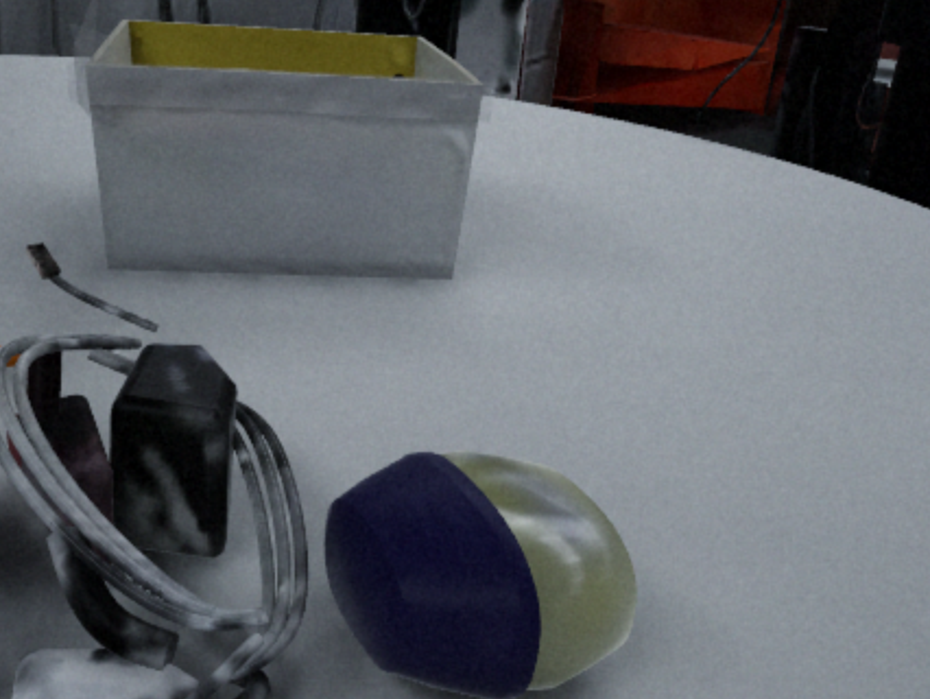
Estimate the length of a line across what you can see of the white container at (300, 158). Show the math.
Physical size ≈ 18.4 cm
Edge pixels: (91, 126), (466, 184)
Apparent size = √((466 − 91)² + (184 − 126)²) = 379 px
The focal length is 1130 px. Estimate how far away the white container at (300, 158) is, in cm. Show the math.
Depth = focal length × physical size ÷ apparent size = 1130 × 18.4 ÷ 379 = 54.9 cm
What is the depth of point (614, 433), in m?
0.433
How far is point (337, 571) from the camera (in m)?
0.291
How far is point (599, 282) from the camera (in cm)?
60.1
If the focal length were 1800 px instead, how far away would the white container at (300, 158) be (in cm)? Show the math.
Depth = focal length × physical size ÷ apparent size = 1800 × 18.4 ÷ 379 = 87.4 cm
